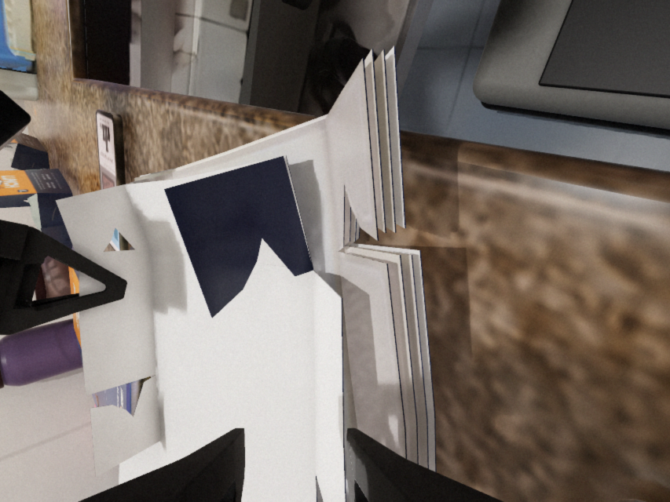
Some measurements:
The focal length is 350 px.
How far ahead of your fingertips is the box being folded at (223, 329), counting only the way the gripper faces?
1. 0.070 meters
2. 0.022 meters
3. 0.039 meters
4. 0.125 meters
=> 4.
fingertips to the phone at (112, 140), full move in tool frame pls
1. 0.205 meters left; 0.156 meters up; 0.299 meters forward
2. 0.205 meters right; 0.156 meters up; 0.299 meters forward
3. 0.205 meters left; 0.156 meters down; 0.299 meters forward
4. 0.205 meters right; 0.156 meters down; 0.299 meters forward
=> 1.
Required end-effector translation to the spot at pixel (166, 296)?
1. 0.104 meters left; 0.009 meters up; 0.174 meters forward
2. 0.104 meters right; 0.009 meters up; 0.174 meters forward
=> 1.
